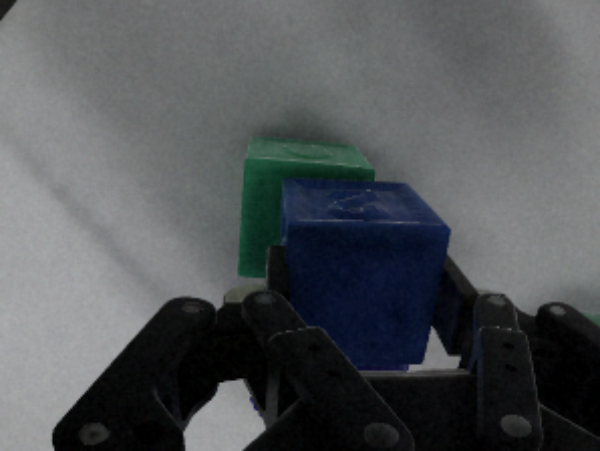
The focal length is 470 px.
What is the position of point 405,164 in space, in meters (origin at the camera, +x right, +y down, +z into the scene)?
(0.057, -0.033, 0.250)

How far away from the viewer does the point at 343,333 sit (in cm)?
16.1

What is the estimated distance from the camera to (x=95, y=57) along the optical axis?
0.22m

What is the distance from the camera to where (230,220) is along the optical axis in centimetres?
25.6

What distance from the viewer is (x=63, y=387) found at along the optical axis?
0.30 metres

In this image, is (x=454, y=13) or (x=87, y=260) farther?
(x=87, y=260)

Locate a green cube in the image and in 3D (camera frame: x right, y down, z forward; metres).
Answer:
(292, 156), at (-0.003, -0.030, 0.205)

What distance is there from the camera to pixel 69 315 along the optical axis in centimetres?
27.4

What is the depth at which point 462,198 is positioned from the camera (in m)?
0.26

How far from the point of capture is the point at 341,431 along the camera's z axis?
0.07m

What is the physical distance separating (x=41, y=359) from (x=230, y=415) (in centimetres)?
13.9

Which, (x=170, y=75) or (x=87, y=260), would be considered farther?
(x=87, y=260)

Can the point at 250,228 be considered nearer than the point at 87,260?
Yes

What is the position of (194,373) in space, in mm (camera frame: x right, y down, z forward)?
(-27, 38, 115)

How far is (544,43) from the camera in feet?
0.75

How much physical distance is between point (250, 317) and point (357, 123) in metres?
0.15

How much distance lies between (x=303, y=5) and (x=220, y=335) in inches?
6.78

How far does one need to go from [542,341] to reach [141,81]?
0.21 m
